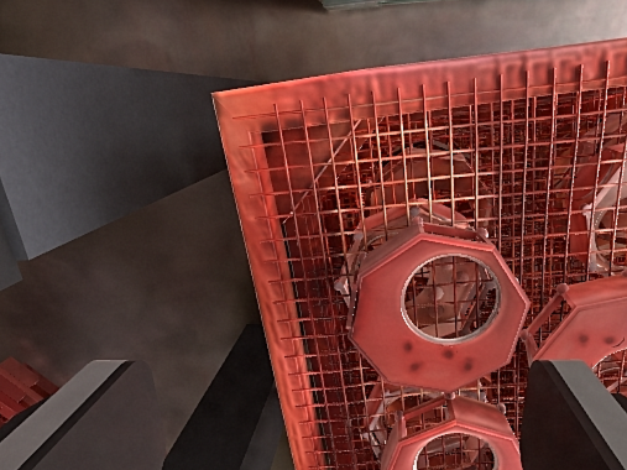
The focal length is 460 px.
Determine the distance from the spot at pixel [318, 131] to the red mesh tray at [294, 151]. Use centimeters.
2.2
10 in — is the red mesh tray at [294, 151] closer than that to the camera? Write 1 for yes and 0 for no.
0
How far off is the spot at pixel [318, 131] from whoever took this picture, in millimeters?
334
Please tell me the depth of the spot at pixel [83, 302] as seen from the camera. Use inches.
53.0
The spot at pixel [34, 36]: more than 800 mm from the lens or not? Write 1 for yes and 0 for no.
1
